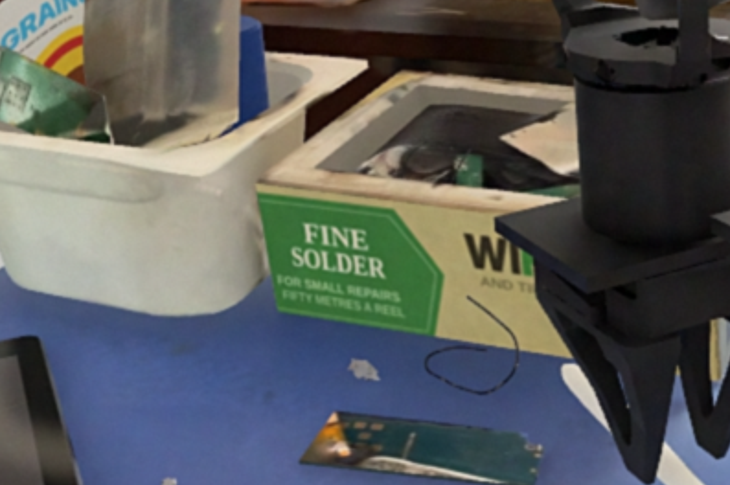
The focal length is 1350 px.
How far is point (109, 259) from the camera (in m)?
0.684
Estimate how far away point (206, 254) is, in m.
0.665
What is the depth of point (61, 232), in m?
0.693
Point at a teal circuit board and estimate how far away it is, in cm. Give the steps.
Position in the image: (451, 445)
Opposite edges: (316, 437), (542, 462)
Span in pixels = sqrt((542 - 316)^2 + (462 - 437)^2) = 227 px
Actual span: about 9.5 cm
Depth = focal length * actual span / span in pixels = 1350 * 9.5 / 227 = 56.5 cm
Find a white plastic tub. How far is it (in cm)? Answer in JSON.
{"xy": [76, 239], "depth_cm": 69.0}
